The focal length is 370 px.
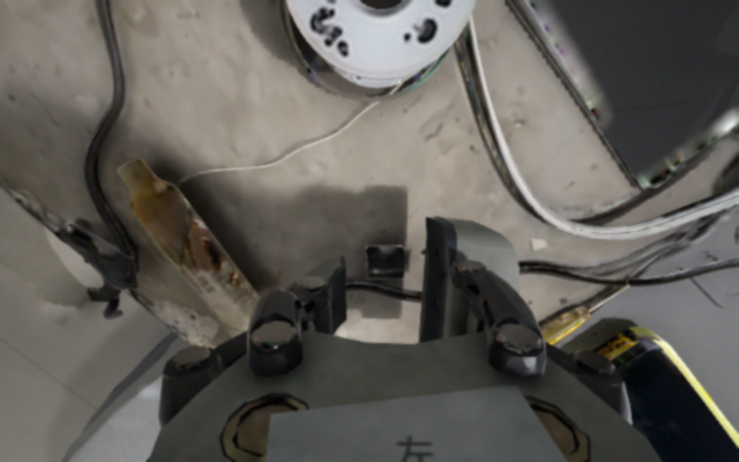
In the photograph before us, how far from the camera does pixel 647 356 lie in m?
0.15

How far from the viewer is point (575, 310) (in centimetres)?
16.7

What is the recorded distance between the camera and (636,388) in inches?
6.11

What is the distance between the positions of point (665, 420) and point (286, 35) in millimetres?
221

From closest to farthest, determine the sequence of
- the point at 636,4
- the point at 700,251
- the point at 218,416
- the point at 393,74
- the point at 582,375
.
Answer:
the point at 218,416 < the point at 582,375 < the point at 393,74 < the point at 636,4 < the point at 700,251

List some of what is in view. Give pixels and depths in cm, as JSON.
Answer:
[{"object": "black cable", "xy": [89, 168], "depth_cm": 14.8}, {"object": "yellow screwdriver", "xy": [557, 326], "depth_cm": 16.6}, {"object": "flux syringe", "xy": [200, 273], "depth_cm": 14.3}, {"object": "small black cap", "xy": [388, 266], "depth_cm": 14.9}]

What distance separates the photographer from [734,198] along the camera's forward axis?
132 millimetres

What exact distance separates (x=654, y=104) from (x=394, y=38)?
0.363ft

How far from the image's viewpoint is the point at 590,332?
0.17 meters

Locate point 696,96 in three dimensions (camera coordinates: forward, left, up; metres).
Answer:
(0.140, -0.124, 0.051)

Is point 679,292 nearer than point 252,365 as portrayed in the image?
No

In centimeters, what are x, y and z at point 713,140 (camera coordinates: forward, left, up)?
(14.4, -13.5, 3.6)

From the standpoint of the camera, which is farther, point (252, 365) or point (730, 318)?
point (730, 318)

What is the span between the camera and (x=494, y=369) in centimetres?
6.5

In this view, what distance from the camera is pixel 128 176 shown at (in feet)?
0.45

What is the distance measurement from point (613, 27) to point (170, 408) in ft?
0.58

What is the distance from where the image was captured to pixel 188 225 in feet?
0.47

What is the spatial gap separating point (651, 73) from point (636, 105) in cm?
1.2
